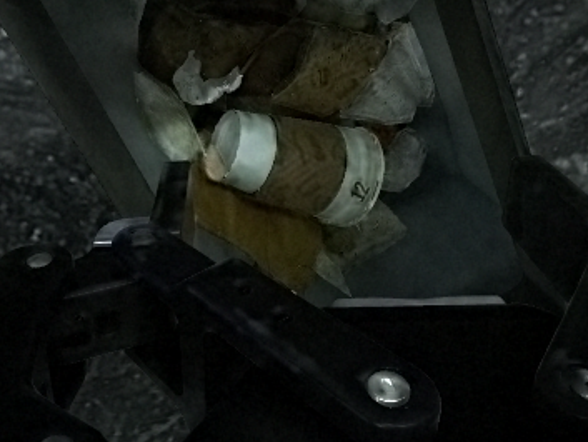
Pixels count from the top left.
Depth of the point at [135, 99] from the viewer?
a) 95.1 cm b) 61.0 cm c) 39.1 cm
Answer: c) 39.1 cm
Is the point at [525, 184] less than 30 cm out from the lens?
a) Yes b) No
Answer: a) Yes
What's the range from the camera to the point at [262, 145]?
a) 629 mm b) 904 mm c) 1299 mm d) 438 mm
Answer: d) 438 mm
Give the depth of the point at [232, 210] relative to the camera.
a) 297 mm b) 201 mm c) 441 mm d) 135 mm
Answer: c) 441 mm
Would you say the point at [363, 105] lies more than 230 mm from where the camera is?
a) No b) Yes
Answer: b) Yes
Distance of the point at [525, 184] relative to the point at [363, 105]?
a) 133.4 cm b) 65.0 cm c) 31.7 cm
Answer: c) 31.7 cm
